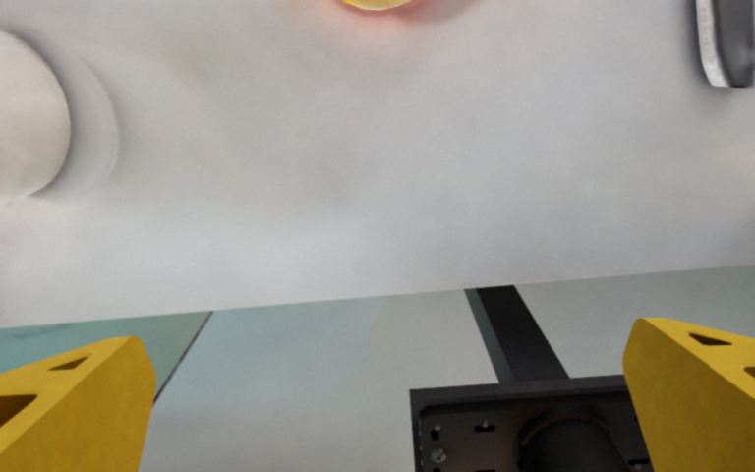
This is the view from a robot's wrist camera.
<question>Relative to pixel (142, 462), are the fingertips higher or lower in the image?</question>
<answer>Higher.</answer>
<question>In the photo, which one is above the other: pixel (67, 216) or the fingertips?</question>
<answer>Pixel (67, 216).</answer>
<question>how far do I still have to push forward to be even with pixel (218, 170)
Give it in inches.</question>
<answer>7.7 inches.</answer>
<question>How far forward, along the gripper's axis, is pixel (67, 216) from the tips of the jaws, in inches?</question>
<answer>7.5 inches.</answer>
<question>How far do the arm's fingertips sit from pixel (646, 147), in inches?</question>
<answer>10.2 inches.</answer>
